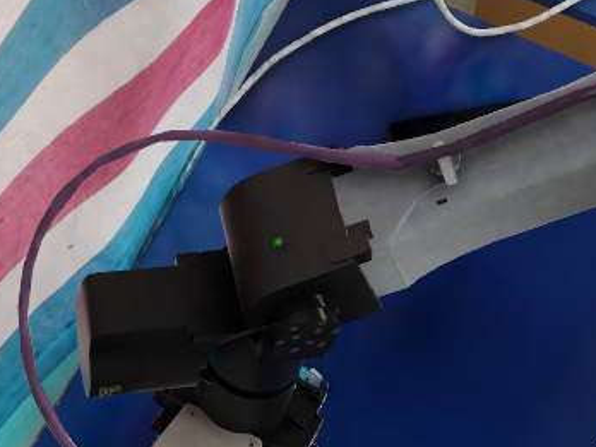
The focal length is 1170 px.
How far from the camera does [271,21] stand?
46.01 inches

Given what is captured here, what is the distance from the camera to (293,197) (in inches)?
22.26

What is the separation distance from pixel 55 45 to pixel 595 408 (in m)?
0.490

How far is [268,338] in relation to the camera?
56.8cm

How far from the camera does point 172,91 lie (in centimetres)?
92.5

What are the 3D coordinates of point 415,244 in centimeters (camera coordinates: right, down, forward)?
(5.5, 1.0, 55.0)

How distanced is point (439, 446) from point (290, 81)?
1.227 ft

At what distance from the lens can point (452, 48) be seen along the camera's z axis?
3.614 ft

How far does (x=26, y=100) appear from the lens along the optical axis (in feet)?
2.602

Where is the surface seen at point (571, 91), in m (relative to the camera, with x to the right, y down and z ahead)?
(0.128, -0.062, 0.550)

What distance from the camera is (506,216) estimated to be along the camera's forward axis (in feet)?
1.822

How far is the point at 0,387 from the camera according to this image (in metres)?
0.920

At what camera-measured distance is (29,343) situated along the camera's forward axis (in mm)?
609

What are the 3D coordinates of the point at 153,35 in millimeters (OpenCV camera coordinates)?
(-106, -138, 862)

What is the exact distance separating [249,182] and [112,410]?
1.276 ft
